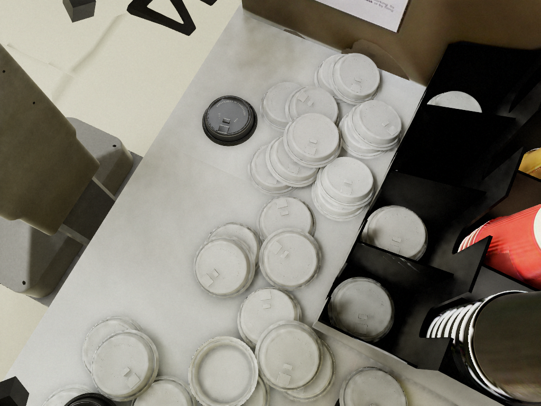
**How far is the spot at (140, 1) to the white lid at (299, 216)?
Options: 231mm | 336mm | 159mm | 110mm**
336mm

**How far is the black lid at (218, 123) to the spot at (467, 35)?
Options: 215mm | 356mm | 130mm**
356mm

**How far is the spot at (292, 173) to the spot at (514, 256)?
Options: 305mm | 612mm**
305mm

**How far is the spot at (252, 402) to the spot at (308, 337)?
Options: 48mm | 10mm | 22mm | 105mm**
105mm

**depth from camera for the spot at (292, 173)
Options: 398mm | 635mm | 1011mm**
635mm

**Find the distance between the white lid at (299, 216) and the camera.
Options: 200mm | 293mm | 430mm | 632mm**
632mm

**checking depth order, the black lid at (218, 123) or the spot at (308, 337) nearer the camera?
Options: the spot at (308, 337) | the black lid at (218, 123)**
the spot at (308, 337)

